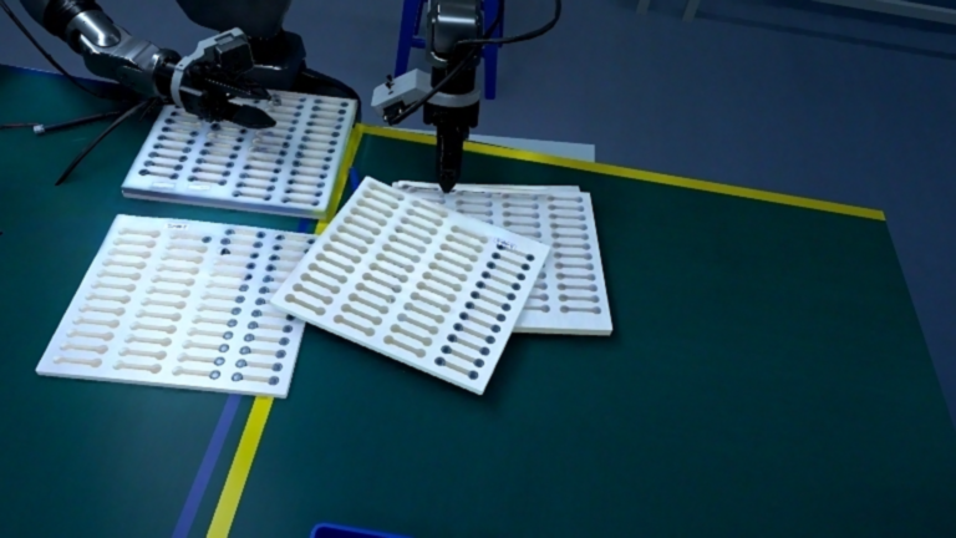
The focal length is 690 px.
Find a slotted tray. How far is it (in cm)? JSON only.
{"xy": [325, 288], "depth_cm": 74.5}
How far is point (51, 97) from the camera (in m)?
0.928
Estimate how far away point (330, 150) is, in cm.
89.5
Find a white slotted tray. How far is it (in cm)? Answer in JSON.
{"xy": [263, 151], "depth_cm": 88.6}
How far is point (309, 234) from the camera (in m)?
0.817
